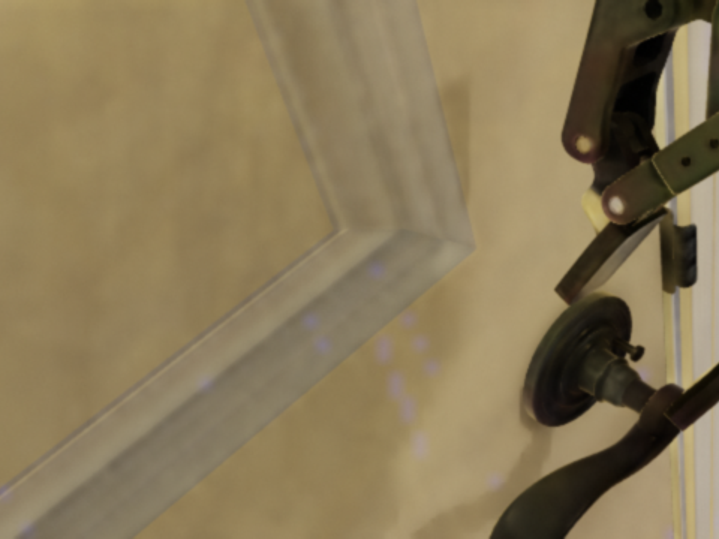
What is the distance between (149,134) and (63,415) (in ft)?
0.258

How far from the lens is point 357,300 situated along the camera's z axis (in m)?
0.309

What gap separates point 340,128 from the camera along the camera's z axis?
27.2cm

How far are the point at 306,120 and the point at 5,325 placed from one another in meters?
0.095

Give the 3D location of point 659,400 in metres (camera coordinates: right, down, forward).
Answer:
(0.120, 0.053, 0.368)

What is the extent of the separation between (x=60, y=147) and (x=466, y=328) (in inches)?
7.04

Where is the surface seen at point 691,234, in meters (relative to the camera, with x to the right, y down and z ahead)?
(0.147, -0.016, 0.407)

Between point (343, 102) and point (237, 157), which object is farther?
point (343, 102)

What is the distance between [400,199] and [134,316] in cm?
10.2

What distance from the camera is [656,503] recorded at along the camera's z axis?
0.555 metres

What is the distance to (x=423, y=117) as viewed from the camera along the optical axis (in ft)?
0.940

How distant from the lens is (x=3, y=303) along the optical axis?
0.719 feet

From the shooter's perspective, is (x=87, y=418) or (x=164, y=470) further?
(x=164, y=470)

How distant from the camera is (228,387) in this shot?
292mm

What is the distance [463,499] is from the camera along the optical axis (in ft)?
1.311

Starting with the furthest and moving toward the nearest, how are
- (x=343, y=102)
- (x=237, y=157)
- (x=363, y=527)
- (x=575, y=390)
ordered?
(x=575, y=390) > (x=363, y=527) > (x=343, y=102) > (x=237, y=157)

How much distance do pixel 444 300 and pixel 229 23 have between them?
0.140 meters

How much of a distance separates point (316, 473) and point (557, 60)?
0.165 m

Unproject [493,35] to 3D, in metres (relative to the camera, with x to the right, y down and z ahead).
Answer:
(0.042, -0.073, 0.286)

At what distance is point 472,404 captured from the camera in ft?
1.217

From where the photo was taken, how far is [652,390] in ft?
1.245

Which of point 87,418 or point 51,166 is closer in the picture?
point 51,166

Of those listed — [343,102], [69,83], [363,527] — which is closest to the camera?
[69,83]
